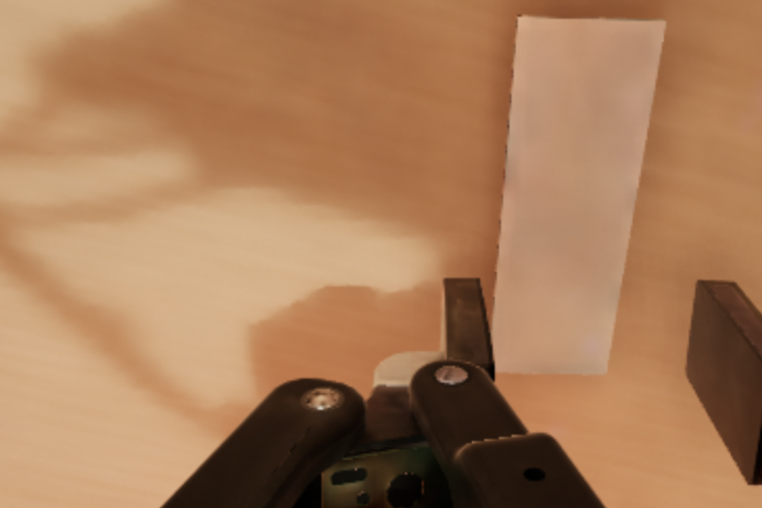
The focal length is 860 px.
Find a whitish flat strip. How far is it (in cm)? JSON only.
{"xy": [545, 287], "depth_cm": 18.8}
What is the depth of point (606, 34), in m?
0.160
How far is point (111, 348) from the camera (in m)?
0.199
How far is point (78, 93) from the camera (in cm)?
16.8
